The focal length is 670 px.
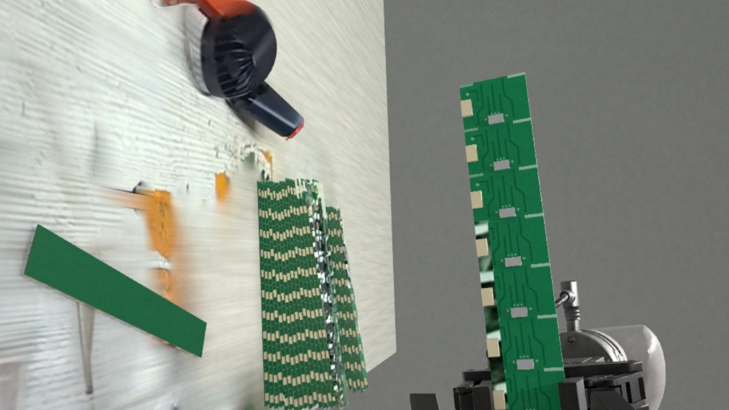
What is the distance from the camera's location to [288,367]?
2.369 ft

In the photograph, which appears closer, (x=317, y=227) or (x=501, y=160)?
(x=501, y=160)

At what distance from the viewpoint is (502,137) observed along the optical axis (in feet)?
0.993

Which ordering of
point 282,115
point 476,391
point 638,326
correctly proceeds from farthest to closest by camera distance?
point 282,115
point 638,326
point 476,391

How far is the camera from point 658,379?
536 millimetres

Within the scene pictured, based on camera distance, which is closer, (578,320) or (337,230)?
(578,320)

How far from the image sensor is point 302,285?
717 mm

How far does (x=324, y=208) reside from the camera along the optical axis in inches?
30.51

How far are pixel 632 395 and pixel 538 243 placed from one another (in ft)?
0.278

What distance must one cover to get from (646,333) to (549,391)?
0.313 metres

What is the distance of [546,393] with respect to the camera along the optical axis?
0.278 meters

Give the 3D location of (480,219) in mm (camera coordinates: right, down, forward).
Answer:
(52, 7, 301)

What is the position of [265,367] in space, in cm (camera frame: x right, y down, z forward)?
(-10.7, 17.7, 72.6)

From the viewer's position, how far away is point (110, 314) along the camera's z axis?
1.495ft

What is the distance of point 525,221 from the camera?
292 millimetres

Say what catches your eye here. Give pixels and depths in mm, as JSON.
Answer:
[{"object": "circuit board strip", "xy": [506, 135], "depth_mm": 302}, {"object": "navy handheld fan", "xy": [233, 25], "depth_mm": 589}]

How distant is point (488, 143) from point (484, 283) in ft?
0.209

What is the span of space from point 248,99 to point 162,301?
229mm
